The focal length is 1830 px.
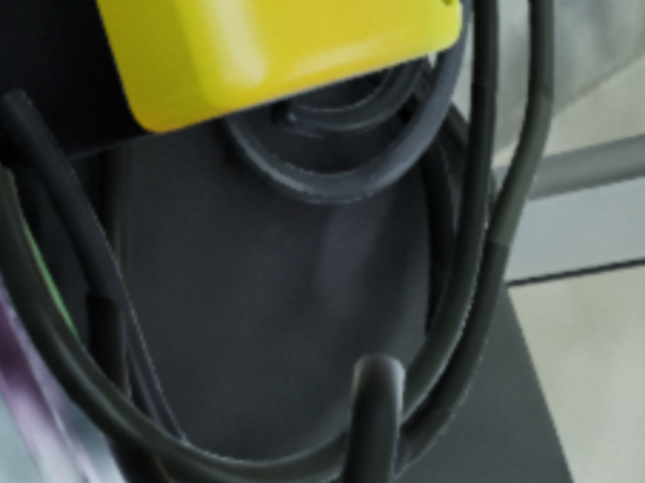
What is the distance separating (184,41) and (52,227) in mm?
53

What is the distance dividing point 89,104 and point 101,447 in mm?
59

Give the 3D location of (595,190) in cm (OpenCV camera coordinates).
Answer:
(19.6, -3.7, 133.7)

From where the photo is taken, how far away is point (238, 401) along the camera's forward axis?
34.6cm

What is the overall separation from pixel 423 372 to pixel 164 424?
54 millimetres

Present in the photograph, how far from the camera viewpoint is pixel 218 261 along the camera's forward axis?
1.139 feet

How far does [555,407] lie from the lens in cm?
198.8

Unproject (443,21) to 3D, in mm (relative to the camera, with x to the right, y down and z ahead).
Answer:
(21, -38, 317)

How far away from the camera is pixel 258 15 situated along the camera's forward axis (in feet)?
0.920

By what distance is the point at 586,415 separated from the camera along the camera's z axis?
203.2 cm

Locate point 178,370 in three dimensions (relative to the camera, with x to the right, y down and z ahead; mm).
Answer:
(-26, 24, 335)

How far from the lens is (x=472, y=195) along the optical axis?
36.5cm

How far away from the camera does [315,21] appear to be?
288 millimetres

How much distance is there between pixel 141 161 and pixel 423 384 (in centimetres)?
6.6

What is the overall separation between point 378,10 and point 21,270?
84 millimetres

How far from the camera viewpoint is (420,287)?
0.394 m

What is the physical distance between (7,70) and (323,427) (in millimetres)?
102

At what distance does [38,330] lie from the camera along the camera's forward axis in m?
0.245
